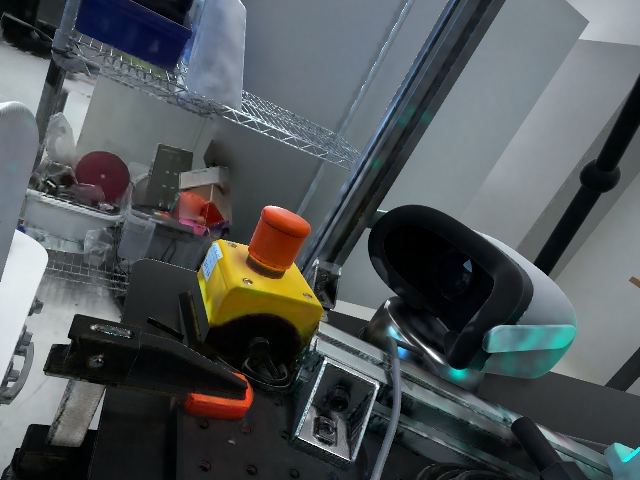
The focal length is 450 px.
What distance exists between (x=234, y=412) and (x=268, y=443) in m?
0.03

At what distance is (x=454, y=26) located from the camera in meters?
0.35

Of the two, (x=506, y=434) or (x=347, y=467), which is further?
(x=506, y=434)

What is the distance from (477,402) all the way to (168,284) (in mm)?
254

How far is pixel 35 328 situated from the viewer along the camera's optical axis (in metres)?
1.18

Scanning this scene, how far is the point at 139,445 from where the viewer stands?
0.761 ft

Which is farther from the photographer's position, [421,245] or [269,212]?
[421,245]

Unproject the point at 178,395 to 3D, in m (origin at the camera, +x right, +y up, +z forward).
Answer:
(-0.077, -0.085, 0.246)

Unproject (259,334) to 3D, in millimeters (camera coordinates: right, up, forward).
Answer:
(-42, -66, 314)

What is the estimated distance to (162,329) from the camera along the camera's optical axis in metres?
0.31

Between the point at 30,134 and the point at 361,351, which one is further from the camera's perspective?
the point at 361,351

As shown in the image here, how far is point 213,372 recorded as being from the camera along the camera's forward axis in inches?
9.89

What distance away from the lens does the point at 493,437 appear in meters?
0.30

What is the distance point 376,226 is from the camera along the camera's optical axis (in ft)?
1.40

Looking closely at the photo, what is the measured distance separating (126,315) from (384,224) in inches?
9.23

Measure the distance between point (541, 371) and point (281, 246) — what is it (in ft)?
0.77

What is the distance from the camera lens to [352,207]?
407 millimetres
